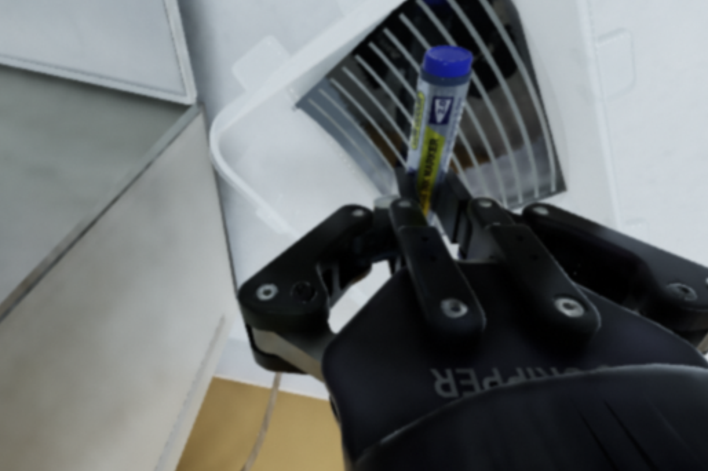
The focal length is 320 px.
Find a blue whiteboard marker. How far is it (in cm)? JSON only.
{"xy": [441, 76], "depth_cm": 11.0}
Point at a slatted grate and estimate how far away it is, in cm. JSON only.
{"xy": [519, 152], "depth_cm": 17.8}
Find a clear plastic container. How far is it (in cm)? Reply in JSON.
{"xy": [280, 134], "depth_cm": 15.8}
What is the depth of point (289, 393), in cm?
44.4
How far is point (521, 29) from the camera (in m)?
0.137
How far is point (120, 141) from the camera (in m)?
0.143
